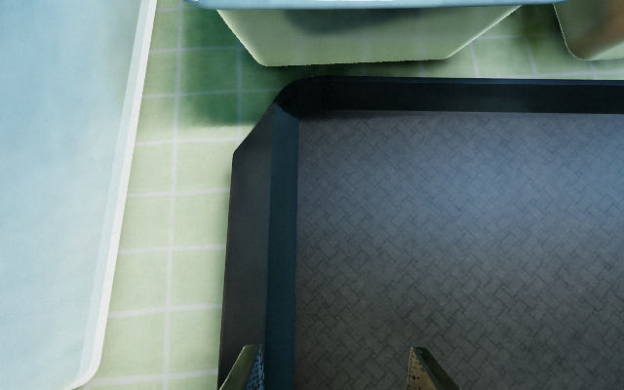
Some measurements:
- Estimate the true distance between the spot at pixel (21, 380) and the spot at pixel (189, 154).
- 14.8 cm
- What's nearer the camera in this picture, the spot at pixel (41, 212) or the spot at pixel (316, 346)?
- the spot at pixel (41, 212)
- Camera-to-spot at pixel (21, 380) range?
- 13.2 cm
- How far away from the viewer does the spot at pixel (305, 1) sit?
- 14.0 cm
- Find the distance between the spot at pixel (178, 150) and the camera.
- 22.0 cm
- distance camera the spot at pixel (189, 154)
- 22.0 cm
